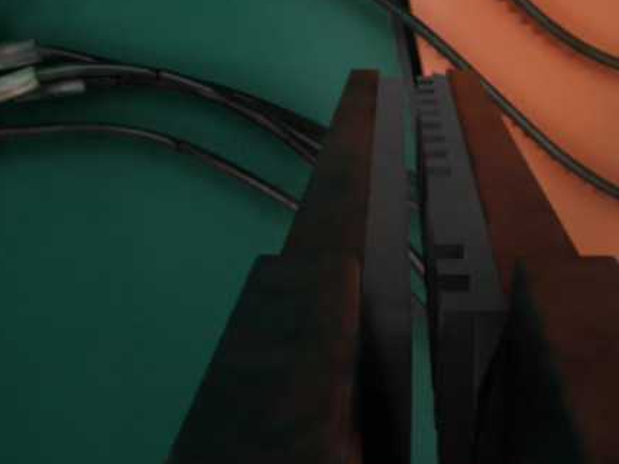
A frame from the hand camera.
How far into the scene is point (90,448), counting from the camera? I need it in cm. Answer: 24.1 centimeters
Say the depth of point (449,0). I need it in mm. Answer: 227 millimeters
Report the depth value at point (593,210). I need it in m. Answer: 0.237 meters
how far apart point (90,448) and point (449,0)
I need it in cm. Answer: 17.5 centimeters
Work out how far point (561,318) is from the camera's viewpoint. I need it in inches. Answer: 1.4 inches
